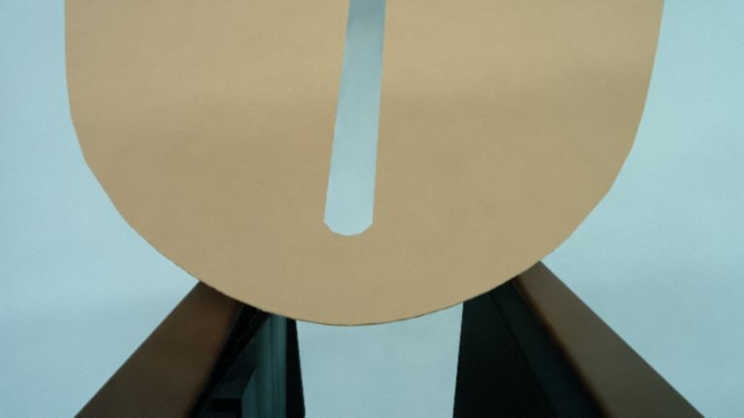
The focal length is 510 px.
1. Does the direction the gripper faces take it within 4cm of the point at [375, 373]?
no
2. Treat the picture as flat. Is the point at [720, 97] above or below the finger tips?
above
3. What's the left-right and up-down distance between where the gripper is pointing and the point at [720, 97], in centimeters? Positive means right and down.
+11.9, -2.1
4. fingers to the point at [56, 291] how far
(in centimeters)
17.0
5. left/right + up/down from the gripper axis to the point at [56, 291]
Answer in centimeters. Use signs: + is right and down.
-11.6, +4.9
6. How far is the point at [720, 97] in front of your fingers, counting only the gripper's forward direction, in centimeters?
11.6
